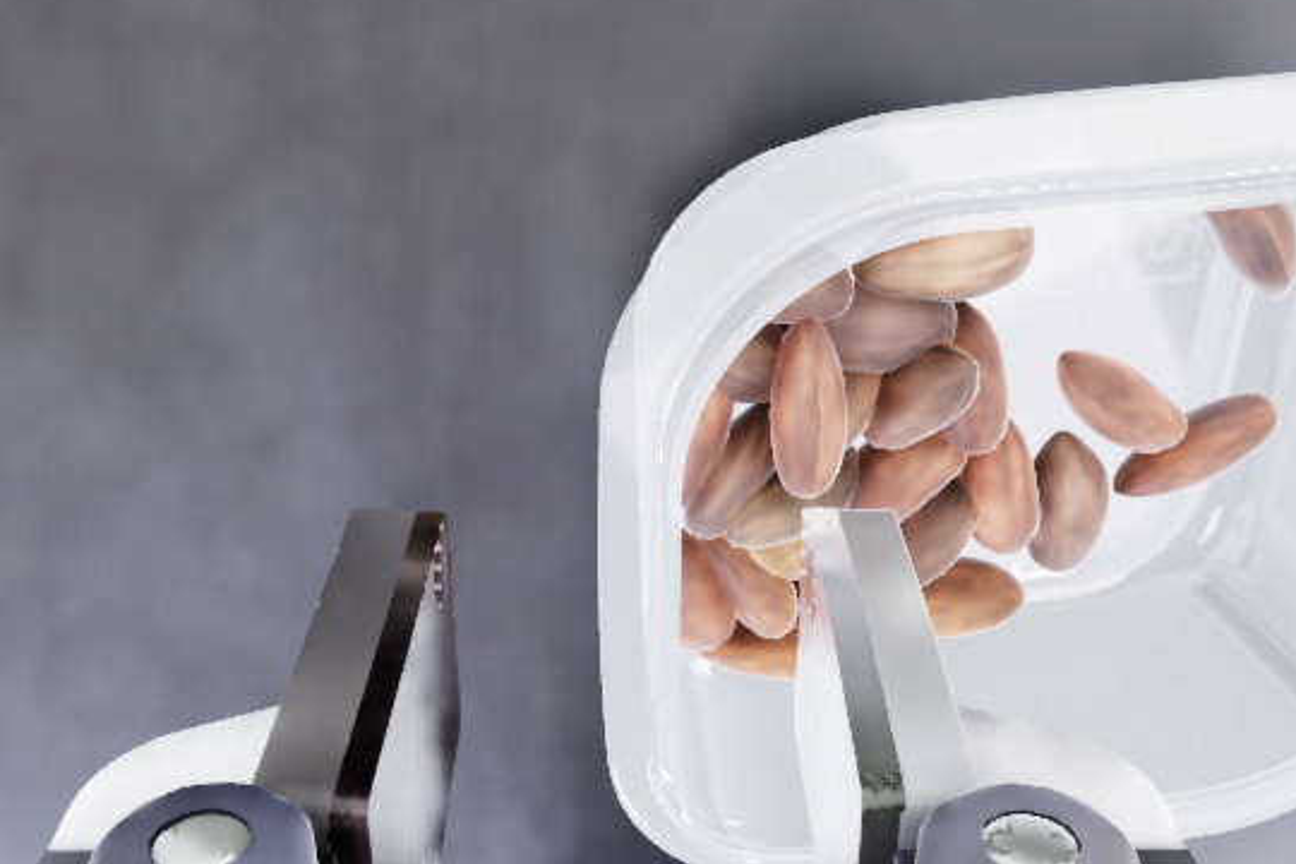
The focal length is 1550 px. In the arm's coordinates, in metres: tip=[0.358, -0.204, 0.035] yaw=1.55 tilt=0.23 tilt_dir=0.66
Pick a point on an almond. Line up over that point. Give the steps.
Almond: at (1254, 418)
Going straight down, the gripper lands at: (612, 537)
Offset right in the image ≈ 0.071 m
Offset up in the image ≈ -0.009 m, after correcting for the viewing angle (in raw pixels, the point is above the landing spot)
Image right, in the arm's axes = (cos(yaw), sin(yaw)) = (cos(1.55), sin(1.55)) = (0.021, 1.000)
Image up, in the arm's axes = (-sin(yaw), cos(yaw)) = (-1.000, 0.021)
Move = offset right * image right + offset up * image up = 0.071 * (0.021, 1.000) + (-0.009) * (-1.000, 0.021) = (0.010, 0.071) m
Target = tip + move = (0.358, -0.204) + (0.010, 0.071) = (0.368, -0.133) m
Distance to move = sqrt(0.010^2 + 0.071^2) = 0.072 m
Lined up before moving (within 0.02 m)? 0.072 >= 0.02, so no
